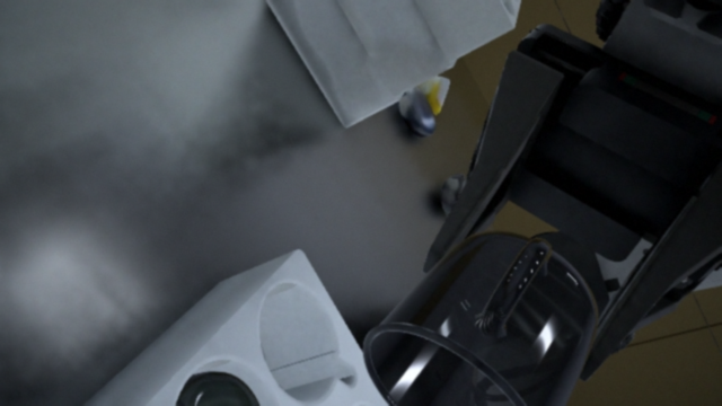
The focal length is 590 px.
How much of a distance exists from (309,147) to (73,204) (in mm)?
227

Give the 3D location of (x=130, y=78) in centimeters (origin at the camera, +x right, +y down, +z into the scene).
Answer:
(-13.2, -7.1, 34.0)

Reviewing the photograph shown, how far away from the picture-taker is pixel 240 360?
0.251 meters

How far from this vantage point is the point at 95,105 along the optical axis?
311 millimetres

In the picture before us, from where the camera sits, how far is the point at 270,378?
10.28 inches

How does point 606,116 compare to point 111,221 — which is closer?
point 606,116

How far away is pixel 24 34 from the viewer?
0.952 ft

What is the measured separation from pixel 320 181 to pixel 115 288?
22.0 cm

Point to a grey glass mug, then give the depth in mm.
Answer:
(536,302), 151 mm

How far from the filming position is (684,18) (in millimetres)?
158

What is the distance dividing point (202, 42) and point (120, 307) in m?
0.208

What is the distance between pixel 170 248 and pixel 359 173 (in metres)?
0.246

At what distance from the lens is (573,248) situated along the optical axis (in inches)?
19.36

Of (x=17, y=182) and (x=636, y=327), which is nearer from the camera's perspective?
(x=636, y=327)

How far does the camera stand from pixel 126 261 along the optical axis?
11.48 inches

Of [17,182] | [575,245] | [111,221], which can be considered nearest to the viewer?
[17,182]

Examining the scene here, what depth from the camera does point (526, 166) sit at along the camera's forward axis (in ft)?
0.786

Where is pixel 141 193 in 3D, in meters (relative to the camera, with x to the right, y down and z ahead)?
(-0.117, -0.005, 0.315)
